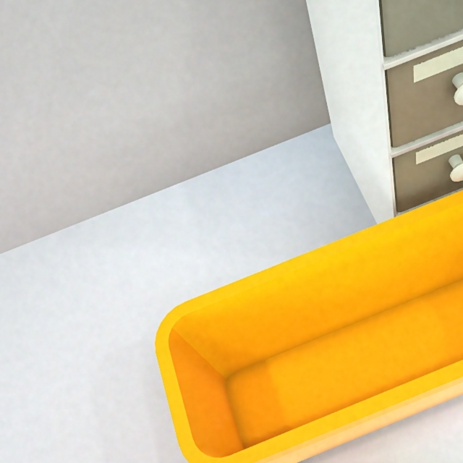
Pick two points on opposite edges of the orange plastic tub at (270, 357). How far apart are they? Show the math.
Real size ≈ 13.4 cm
Edge pixels: (337, 240), (408, 416)
Size in pixels = √((408 - 337)² + (416 - 240)²) = 190 px
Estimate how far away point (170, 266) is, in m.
0.583
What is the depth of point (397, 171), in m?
0.430
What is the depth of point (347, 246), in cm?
44.0
